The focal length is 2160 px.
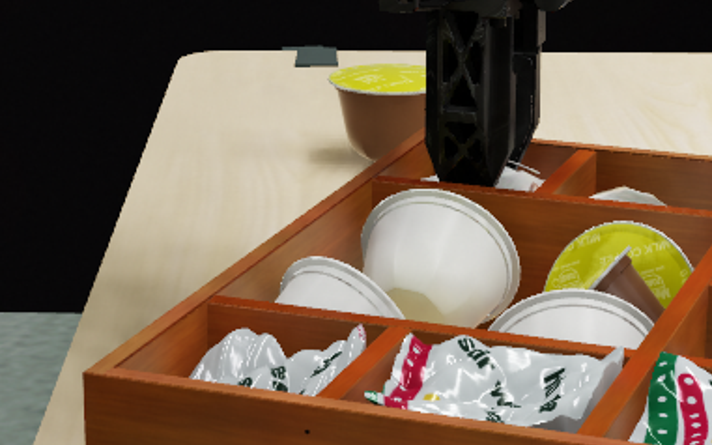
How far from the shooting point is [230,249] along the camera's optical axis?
0.796 meters

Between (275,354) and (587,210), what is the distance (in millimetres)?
148

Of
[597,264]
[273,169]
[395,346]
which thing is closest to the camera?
[395,346]

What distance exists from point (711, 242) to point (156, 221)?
0.803ft

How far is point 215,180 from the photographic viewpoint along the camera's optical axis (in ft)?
2.901

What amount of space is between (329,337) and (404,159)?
16.7 centimetres

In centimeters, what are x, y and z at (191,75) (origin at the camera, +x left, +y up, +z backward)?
(8.1, 7.2, -106.3)

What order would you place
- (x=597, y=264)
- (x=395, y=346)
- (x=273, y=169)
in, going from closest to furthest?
(x=395, y=346) → (x=597, y=264) → (x=273, y=169)

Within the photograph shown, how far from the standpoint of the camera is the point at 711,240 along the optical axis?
672 millimetres

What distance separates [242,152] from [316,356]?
0.367 meters

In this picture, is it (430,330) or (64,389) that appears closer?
(430,330)

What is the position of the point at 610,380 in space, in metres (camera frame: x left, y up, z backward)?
(-0.064, -0.040, -0.541)

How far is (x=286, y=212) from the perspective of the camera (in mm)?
842

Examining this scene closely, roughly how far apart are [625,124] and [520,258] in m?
0.293

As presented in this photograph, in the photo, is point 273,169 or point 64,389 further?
point 273,169

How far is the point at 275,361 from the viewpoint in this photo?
57.6 cm

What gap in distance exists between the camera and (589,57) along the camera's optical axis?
1.108m

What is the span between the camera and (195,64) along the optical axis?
1.086m

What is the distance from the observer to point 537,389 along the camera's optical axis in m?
0.549

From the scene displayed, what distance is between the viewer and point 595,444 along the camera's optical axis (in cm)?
49.5

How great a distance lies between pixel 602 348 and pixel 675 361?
2.2 cm

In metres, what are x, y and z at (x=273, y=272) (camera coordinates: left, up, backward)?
(0.024, -0.015, -0.635)

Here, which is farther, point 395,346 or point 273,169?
point 273,169
